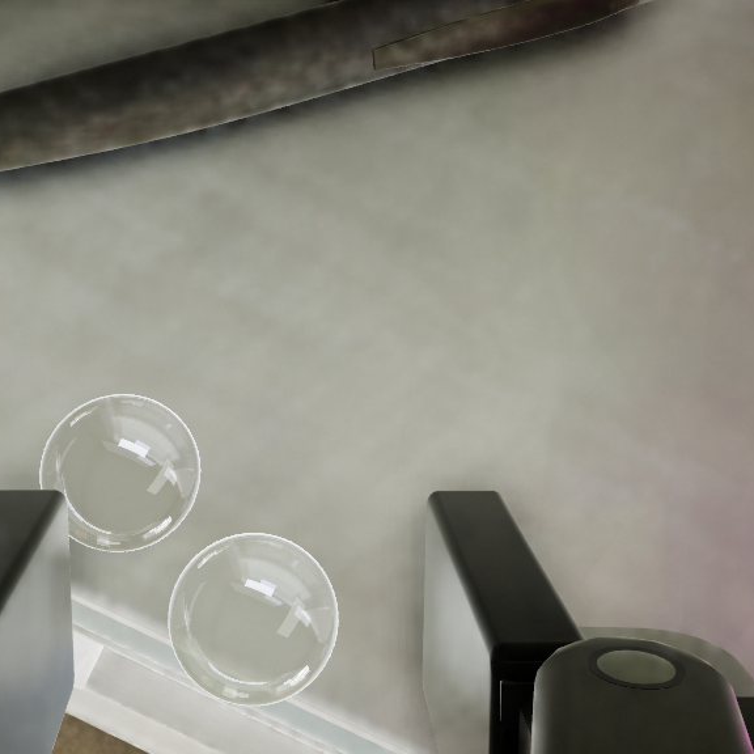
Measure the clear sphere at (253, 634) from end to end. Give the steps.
Physical size ≈ 1.9 cm
Edges: (253, 533), (253, 705)
Apparent size = 705 - 533 = 172 px
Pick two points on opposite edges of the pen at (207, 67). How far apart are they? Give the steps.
Physical size ≈ 1.1 cm
Edges: (199, 38), (222, 122)
Apparent size = √((222 - 199)² + (122 - 38)²) = 87 px
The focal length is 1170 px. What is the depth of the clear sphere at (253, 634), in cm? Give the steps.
Distance = focal length · physical size / apparent size = 1170 · 1.9 / 172 = 12.9 cm
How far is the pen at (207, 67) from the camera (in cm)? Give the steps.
Distance = focal length · physical size / apparent size = 1170 · 1.1 / 87 = 14.8 cm
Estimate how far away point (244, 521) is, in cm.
14.1
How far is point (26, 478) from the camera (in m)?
0.14
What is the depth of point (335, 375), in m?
0.15
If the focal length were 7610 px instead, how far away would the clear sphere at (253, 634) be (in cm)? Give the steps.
Distance = focal length · physical size / apparent size = 7610 · 1.9 / 172 = 84.1 cm
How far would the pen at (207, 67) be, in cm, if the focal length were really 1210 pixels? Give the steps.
Distance = focal length · physical size / apparent size = 1210 · 1.1 / 87 = 15.3 cm
